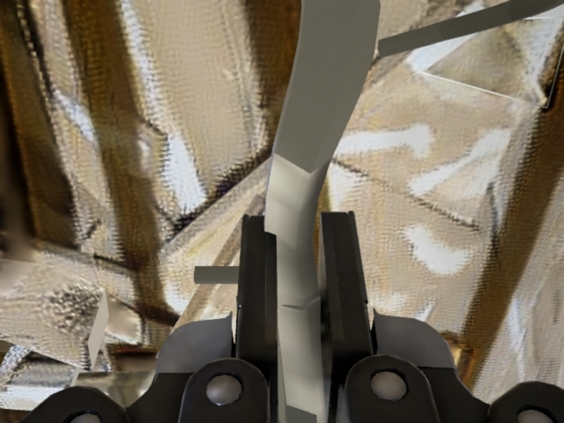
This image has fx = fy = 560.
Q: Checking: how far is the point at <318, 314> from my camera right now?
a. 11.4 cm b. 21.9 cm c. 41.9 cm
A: a
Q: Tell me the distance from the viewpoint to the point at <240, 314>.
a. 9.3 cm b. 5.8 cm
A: a
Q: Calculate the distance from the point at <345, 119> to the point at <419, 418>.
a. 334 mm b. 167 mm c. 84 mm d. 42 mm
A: d
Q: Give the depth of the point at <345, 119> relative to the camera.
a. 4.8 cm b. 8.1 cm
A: b
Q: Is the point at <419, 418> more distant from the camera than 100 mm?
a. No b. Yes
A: a
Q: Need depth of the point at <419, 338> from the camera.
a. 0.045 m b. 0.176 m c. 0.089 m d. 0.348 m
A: c
